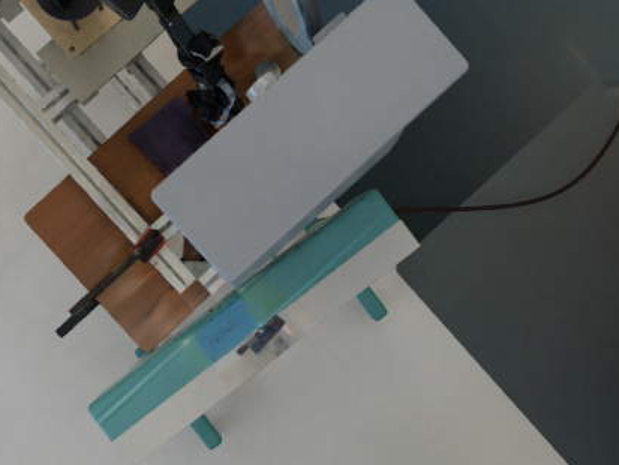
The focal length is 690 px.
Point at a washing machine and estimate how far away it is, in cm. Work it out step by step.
Location: (272, 155)
Endpoints: (191, 242), (433, 24)
Size in pixels = sqrt((433 - 191)^2 + (242 - 24)^2) = 326 px
Physical size ≈ 36.4 cm
Depth = focal length * physical size / size in pixels = 690 * 36.4 / 326 = 77.0 cm
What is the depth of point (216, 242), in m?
0.754
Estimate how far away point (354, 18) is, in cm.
76.1
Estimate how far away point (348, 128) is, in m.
0.761
